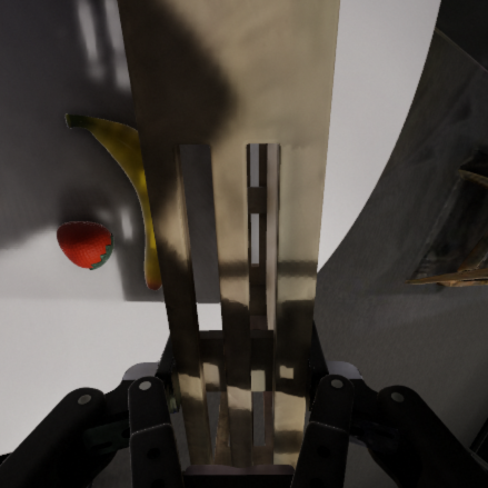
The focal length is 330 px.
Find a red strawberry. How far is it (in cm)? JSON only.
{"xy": [87, 241], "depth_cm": 29.4}
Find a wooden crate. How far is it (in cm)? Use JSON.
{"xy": [190, 52], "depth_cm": 8.2}
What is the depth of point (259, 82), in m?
0.085
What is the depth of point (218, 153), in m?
0.093
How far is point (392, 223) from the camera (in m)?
1.768
